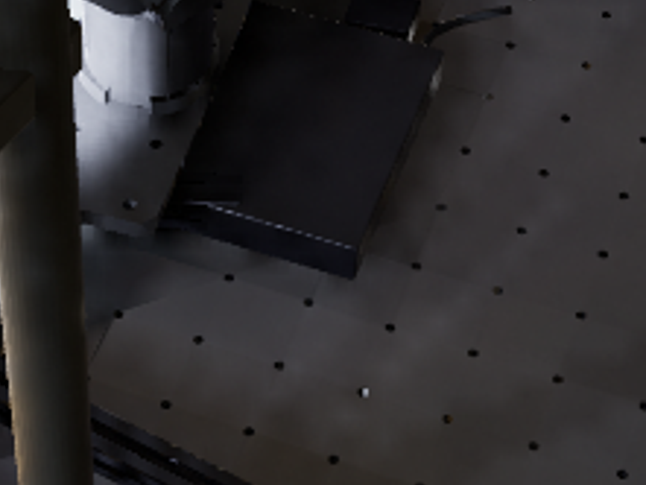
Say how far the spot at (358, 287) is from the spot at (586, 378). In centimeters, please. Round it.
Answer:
~11 centimeters
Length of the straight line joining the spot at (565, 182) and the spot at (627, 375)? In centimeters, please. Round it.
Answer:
~12 centimeters
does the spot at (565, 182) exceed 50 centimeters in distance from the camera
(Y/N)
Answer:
Y
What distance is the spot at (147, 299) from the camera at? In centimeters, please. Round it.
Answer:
~97 centimeters
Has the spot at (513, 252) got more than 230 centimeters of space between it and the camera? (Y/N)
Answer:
N
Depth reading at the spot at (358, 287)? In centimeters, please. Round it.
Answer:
~98 centimeters
